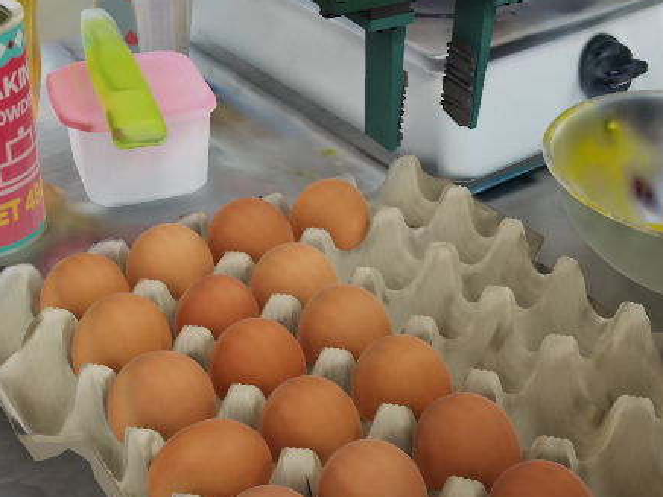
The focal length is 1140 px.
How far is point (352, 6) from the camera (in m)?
0.528
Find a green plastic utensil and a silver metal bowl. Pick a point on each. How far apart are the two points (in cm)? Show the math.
Green plastic utensil: pixel (130, 116), depth ≈ 65.9 cm
Silver metal bowl: pixel (595, 143), depth ≈ 71.4 cm
Difference across the image ≈ 28.0 cm
Depth difference = 71.4 - 65.9 = 5.5 cm
Total distance = √(difference across the image² + depth difference²) = √(28.0² + 5.5²) = 28.5 cm
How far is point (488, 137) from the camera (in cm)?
73.0
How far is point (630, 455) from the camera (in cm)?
49.6
